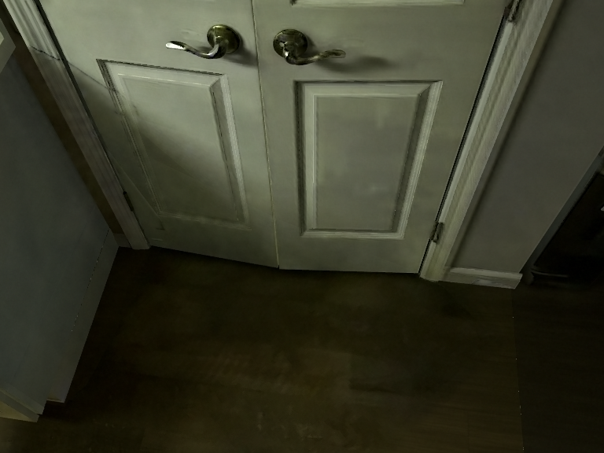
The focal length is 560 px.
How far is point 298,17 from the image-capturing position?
1.041 meters

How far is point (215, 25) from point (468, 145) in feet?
2.056

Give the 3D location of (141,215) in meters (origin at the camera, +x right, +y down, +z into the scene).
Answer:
(-0.512, -0.034, 1.759)

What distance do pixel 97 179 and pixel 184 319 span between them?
52.3 cm

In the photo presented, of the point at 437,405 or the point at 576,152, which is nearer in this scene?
the point at 576,152

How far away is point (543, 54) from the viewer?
1.091 meters

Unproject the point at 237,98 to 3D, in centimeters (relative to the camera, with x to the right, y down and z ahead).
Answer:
(-14.4, -28.3, 123.8)

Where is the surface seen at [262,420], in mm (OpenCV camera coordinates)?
(-116, 562, 1623)

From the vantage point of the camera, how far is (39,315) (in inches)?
57.51

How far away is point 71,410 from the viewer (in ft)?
5.372

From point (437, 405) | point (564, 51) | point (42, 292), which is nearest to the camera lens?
point (564, 51)

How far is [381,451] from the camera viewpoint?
157.7 centimetres

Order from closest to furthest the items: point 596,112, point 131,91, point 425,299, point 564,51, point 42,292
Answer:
point 564,51
point 596,112
point 131,91
point 42,292
point 425,299

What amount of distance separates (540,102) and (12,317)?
129.9 cm

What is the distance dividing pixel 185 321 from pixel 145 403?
0.915 ft

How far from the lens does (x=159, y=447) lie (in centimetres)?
158.3

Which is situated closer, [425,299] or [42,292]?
[42,292]

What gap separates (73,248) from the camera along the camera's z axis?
63.55 inches

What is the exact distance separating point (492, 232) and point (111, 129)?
3.523 feet

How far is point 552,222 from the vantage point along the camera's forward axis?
153.2cm

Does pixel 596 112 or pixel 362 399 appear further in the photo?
pixel 362 399

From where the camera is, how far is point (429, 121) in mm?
1268

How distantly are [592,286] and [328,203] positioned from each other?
944mm
